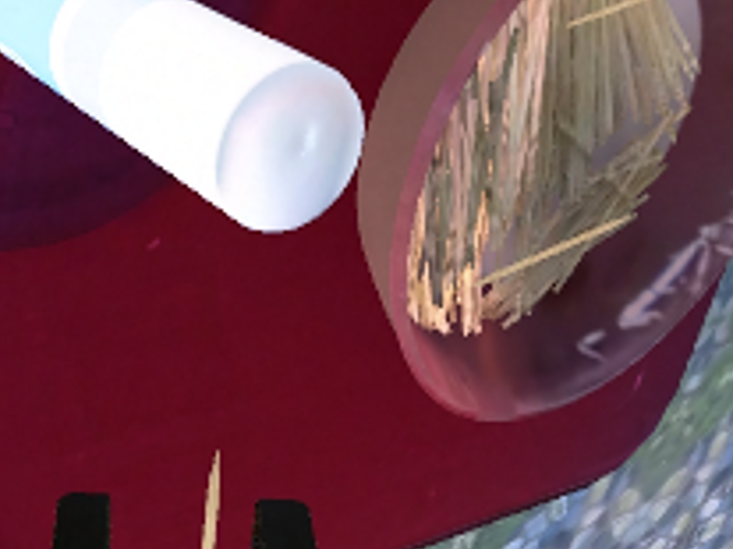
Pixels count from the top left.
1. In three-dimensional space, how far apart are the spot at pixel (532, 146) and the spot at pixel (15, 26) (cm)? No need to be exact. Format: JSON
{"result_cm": 17}
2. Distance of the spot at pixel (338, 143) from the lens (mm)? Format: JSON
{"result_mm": 138}
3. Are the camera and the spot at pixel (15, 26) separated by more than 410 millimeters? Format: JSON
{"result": false}
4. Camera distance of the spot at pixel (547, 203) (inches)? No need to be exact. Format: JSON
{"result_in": 13}
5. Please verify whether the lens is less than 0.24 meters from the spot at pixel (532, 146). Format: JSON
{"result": false}
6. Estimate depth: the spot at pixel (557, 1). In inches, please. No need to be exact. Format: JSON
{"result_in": 12}
